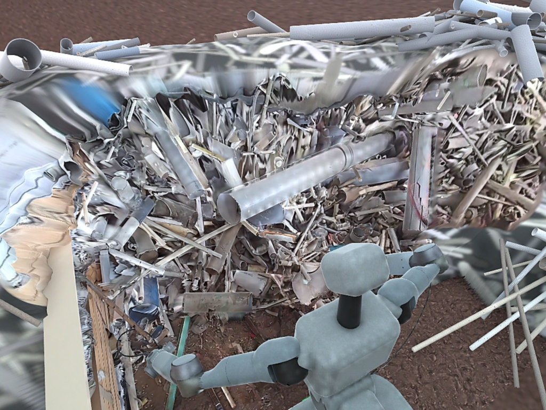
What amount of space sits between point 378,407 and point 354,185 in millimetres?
1615

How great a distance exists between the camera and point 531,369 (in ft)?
6.502

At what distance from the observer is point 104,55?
2.486 metres

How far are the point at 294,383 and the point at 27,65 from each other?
7.956 feet

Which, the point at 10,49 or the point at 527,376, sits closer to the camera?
the point at 527,376

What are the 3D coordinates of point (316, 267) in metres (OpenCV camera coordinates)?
(0.246, 0.351, 2.252)

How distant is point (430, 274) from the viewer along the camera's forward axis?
1.477 metres

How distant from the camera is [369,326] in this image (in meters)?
1.211

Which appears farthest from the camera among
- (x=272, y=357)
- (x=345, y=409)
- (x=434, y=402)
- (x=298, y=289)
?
(x=298, y=289)

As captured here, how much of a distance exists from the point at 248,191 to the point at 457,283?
1.352 metres

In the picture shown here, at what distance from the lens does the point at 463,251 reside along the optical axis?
95.63 inches

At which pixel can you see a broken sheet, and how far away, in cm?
(316, 286), 219.0 cm

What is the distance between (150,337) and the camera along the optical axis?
1.683 metres

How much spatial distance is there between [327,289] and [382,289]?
852 millimetres

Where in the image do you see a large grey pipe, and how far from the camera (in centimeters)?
(354,150), 252.8 centimeters

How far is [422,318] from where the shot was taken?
217.4 cm

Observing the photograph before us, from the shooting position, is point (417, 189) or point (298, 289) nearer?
point (298, 289)

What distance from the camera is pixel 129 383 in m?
1.752

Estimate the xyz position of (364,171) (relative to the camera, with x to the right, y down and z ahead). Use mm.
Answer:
(627, -227, 2742)

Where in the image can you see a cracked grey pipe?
[415, 211]
